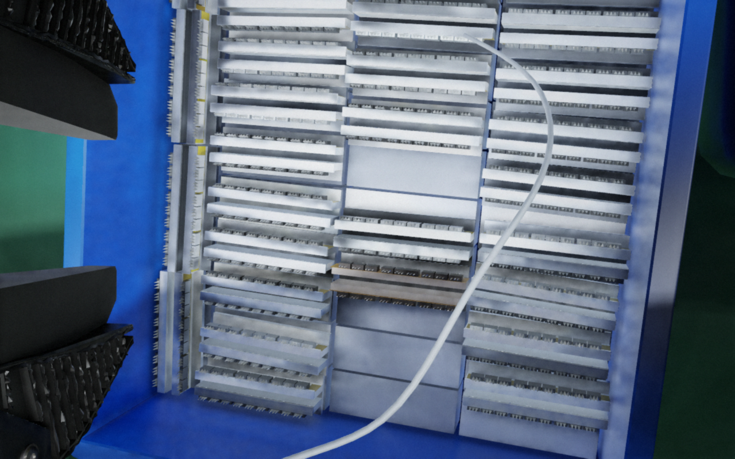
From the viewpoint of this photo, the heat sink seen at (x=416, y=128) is 23 in away.
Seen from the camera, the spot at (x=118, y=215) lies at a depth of 23 in.
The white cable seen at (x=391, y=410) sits 12 in from the camera.
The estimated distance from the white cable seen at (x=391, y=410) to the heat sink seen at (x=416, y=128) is 13 in.
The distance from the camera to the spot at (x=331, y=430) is 24 in.
